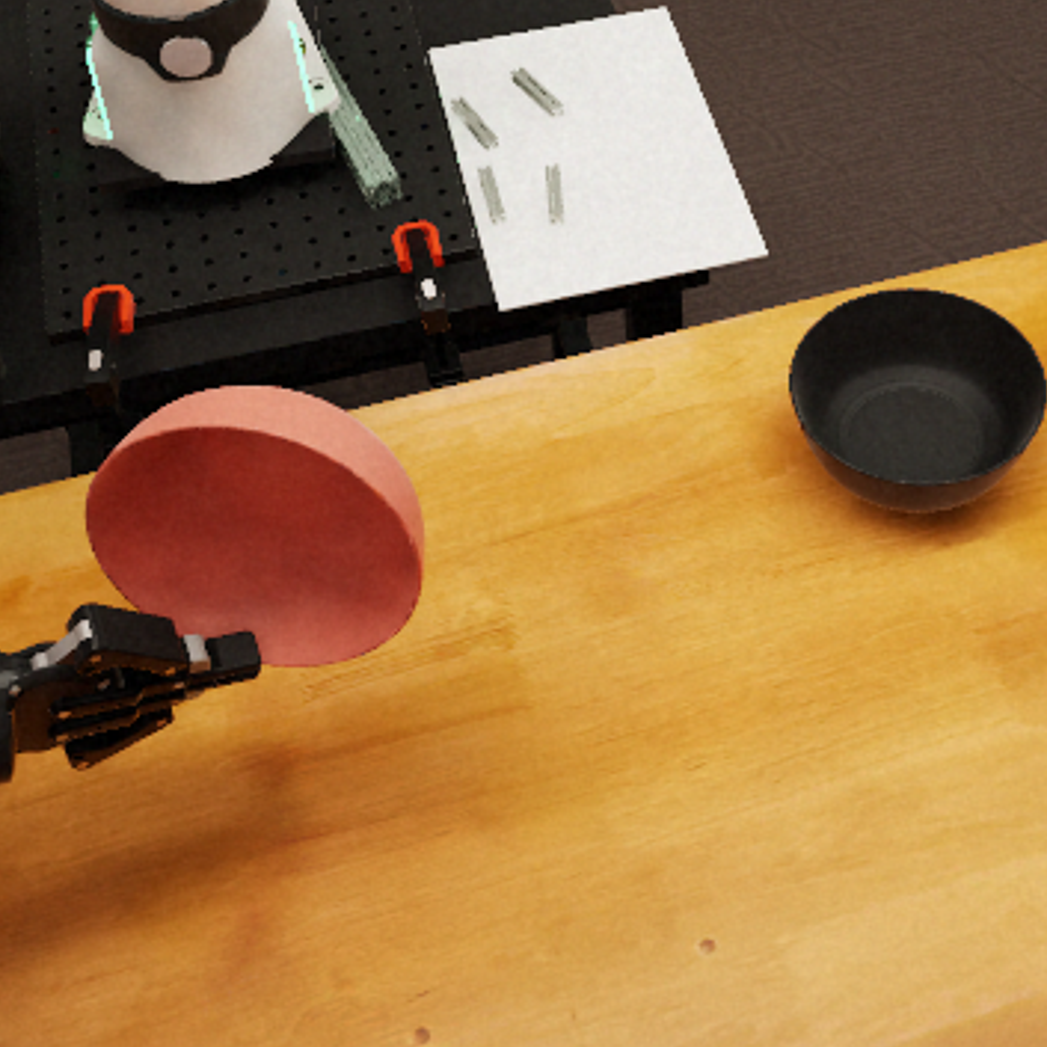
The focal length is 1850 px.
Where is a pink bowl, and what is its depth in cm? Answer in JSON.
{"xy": [301, 541], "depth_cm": 99.8}
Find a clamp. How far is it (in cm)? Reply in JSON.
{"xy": [440, 357], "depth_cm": 132.2}
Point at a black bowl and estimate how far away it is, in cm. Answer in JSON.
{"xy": [941, 416], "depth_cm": 127.1}
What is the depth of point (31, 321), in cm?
131.9
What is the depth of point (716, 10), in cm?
274.0
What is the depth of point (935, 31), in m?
2.710
